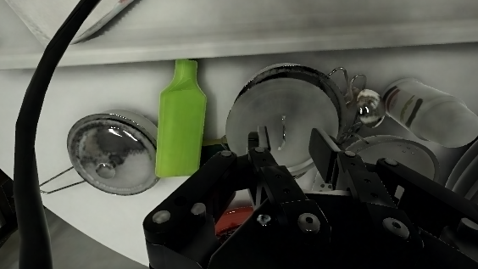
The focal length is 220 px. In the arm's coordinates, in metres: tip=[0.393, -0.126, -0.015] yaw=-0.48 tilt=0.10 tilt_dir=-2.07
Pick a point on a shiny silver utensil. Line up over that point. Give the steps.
Shiny silver utensil: pixel (366, 101)
Spot straight below the gripper: (283, 127)
Gap right in the picture ≈ 0.076 m
Gap up in the picture ≈ 0.016 m
Picture right, in the arm's axes = (cos(yaw), sin(yaw)) = (cos(-0.48), sin(-0.48)) = (0.887, -0.462)
Picture up, in the arm's axes = (-sin(yaw), cos(yaw)) = (0.462, 0.887)
Move = gap right × picture right + gap up × picture up = 0.076 × (0.887, -0.462) + 0.016 × (0.462, 0.887) = (0.075, -0.021) m
Goal = tip + move = (0.393, -0.126) + (0.075, -0.021) = (0.468, -0.147) m
Length of the move = √(0.075² + (-0.021)²) = 0.078 m
Lined up to begin with (within 0.02 m)? 0.078 ≥ 0.02, so no
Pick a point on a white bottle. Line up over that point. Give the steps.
White bottle: pixel (428, 105)
Spot straight below the gripper: (283, 127)
Gap right in the picture ≈ 0.107 m
Gap up in the picture ≈ 0.026 m
Picture right, in the arm's axes = (cos(yaw), sin(yaw)) = (cos(-0.48), sin(-0.48)) = (0.887, -0.462)
Picture up, in the arm's axes = (-sin(yaw), cos(yaw)) = (0.462, 0.887)
Move = gap right × picture right + gap up × picture up = 0.107 × (0.887, -0.462) + 0.026 × (0.462, 0.887) = (0.107, -0.026) m
Goal = tip + move = (0.393, -0.126) + (0.107, -0.026) = (0.500, -0.152) m
Length of the move = √(0.107² + (-0.026)²) = 0.110 m
Lined up to begin with (within 0.02 m)? 0.110 ≥ 0.02, so no
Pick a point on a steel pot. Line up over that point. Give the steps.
Steel pot: pixel (341, 104)
Spot straight below the gripper: (283, 127)
Gap right in the picture ≈ 0.047 m
Gap up in the picture ≈ 0.018 m
Picture right, in the arm's axes = (cos(yaw), sin(yaw)) = (cos(-0.48), sin(-0.48)) = (0.887, -0.462)
Picture up, in the arm's axes = (-sin(yaw), cos(yaw)) = (0.462, 0.887)
Move = gap right × picture right + gap up × picture up = 0.047 × (0.887, -0.462) + 0.018 × (0.462, 0.887) = (0.050, -0.006) m
Goal = tip + move = (0.393, -0.126) + (0.050, -0.006) = (0.443, -0.132) m
Length of the move = √(0.050² + (-0.006)²) = 0.050 m
Lined up to begin with (within 0.02 m)? 0.050 ≥ 0.02, so no
